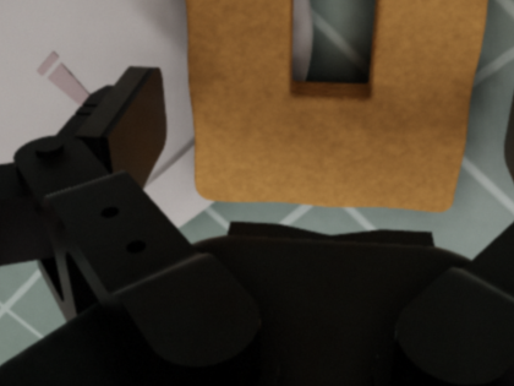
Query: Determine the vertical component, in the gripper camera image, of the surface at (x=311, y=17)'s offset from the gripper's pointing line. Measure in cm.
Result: Up: 1.6 centimeters.
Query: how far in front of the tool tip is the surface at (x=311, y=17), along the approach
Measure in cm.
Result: 1.7 centimeters.
